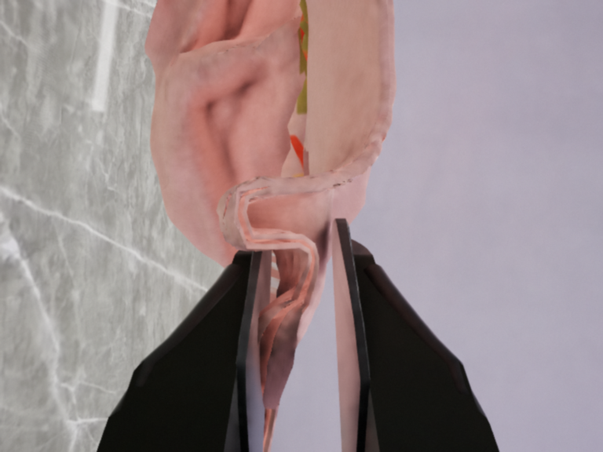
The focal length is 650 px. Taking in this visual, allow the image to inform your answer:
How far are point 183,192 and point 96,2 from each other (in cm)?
20.0

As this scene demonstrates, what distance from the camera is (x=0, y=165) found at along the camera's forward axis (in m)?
0.341

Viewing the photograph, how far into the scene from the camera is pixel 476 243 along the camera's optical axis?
0.538 metres

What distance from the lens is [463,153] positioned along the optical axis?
54.7 cm

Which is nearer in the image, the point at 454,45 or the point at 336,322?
the point at 336,322

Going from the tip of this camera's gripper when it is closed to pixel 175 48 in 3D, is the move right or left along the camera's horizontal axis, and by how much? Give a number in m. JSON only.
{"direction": "left", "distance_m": 0.053}

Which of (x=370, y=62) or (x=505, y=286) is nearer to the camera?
(x=370, y=62)

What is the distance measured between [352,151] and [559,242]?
437 mm

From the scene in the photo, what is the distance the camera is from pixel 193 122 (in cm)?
25.6

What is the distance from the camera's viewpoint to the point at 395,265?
56.0cm

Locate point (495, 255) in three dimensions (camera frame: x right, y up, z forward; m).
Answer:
(0.159, -0.024, 0.533)

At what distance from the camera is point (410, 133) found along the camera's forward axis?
563mm

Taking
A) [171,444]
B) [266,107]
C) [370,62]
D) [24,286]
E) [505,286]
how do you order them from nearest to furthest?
[171,444]
[370,62]
[266,107]
[24,286]
[505,286]

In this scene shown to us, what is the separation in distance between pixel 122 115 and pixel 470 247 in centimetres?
29.5

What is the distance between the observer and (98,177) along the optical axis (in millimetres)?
418

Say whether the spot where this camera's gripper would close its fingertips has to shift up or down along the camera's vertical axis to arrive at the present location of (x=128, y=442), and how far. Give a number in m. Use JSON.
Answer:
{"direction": "down", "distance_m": 0.022}

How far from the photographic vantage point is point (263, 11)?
0.275 meters

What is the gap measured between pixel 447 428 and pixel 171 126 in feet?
0.624

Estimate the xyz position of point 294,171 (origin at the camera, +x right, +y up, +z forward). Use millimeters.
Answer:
(-2, 19, 231)

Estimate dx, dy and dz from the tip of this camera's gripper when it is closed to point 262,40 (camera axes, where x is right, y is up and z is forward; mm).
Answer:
(-14, 77, 77)

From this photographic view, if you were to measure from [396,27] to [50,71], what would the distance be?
31.7 centimetres

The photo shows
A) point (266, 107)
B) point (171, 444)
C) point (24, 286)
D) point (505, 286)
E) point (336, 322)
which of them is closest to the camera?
point (171, 444)

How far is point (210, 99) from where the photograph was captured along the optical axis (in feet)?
0.856

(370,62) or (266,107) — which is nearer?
(370,62)

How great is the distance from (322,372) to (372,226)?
137mm

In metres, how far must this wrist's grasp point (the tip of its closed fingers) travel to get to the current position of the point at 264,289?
0.023

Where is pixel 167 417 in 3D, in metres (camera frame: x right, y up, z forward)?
(-0.020, -0.028, 0.096)
